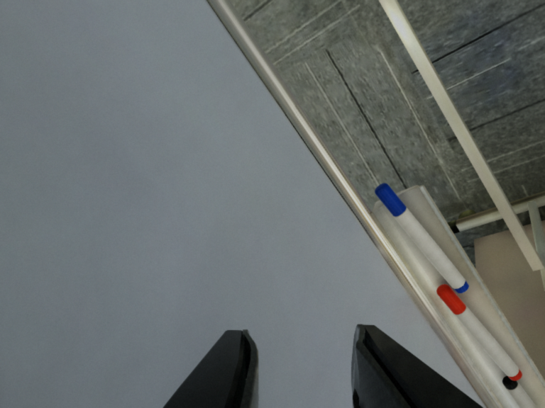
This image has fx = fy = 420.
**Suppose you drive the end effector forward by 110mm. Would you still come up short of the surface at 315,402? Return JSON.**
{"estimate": false}

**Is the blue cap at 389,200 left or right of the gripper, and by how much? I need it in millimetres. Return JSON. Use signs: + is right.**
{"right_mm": 73}

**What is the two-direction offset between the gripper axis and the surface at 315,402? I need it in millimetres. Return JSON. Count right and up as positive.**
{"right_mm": 13, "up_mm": -96}

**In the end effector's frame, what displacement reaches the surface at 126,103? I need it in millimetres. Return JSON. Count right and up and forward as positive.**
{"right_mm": -66, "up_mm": 34, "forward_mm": 111}

